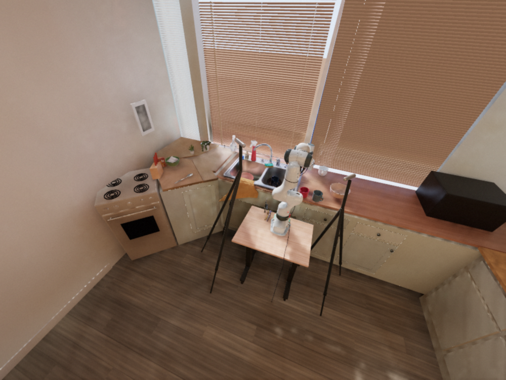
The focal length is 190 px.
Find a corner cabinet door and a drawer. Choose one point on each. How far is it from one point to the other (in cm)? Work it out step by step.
Corner cabinet door: pixel (196, 209), depth ≈ 224.1 cm
Drawer: pixel (370, 229), depth ≈ 178.3 cm
Offset in the image plane ≈ 176.5 cm
Depth offset = 224.1 − 178.3 = 45.8 cm
Distance = √(offset in the image plane² + depth offset²) = √(176.5² + 45.8²) = 182.3 cm
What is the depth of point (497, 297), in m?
1.344
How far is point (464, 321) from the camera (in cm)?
152.1
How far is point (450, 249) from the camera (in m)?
1.613
